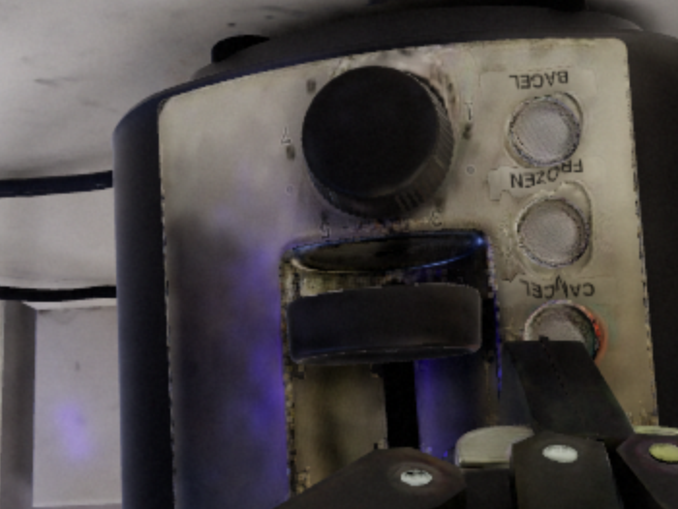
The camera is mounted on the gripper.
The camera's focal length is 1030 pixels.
Input: Along the viewing direction, how far away is the point at (235, 498)?
Output: roughly 7.9 inches
Input: Which is at less depth: the point at (585, 60) or the point at (86, 351)?
Output: the point at (585, 60)
Input: Tell me the distance from the viewpoint to the point at (206, 388).
Output: roughly 8.2 inches
Input: For the log: distance between the point at (374, 45) and the point at (235, 498)?
Output: roughly 3.7 inches
Input: How far away does the point at (374, 45) sit from the point where this was shot?
Output: roughly 8.1 inches
